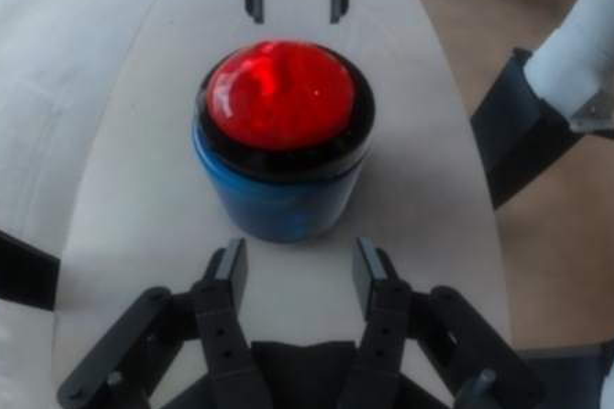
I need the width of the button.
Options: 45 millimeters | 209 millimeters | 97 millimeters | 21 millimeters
97 millimeters

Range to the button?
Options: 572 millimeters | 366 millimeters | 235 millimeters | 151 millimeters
151 millimeters

